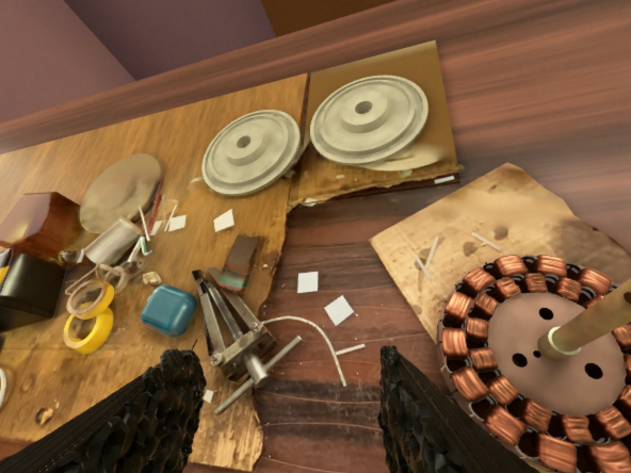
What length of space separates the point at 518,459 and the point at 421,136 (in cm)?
34.3

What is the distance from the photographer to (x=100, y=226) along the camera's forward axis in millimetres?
431

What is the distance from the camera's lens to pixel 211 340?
28.1 centimetres

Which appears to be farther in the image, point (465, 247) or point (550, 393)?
point (465, 247)

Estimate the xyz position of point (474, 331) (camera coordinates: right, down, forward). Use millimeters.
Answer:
(103, 62, 208)

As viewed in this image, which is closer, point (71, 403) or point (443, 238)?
point (443, 238)

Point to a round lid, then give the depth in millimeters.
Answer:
(103, 207), 449 millimeters

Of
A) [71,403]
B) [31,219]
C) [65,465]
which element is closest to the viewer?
[65,465]

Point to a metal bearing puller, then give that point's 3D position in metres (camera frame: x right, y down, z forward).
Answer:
[243, 352], at (-0.061, 0.098, 0.272)

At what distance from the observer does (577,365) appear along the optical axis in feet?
0.628

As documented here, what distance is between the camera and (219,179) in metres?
0.395

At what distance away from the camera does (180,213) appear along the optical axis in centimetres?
40.5

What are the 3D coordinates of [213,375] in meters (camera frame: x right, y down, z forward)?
(-0.092, 0.125, 0.290)

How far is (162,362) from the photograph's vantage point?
0.064 m

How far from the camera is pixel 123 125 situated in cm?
55.5

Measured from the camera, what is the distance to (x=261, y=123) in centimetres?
42.1

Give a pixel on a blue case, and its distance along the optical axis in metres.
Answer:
(163, 313), 0.316 metres

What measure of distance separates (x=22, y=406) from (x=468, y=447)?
472 mm

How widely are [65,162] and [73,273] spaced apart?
9.89 inches

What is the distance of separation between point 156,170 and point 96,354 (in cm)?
24.0

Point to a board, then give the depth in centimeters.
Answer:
(322, 180), 35.9 centimeters
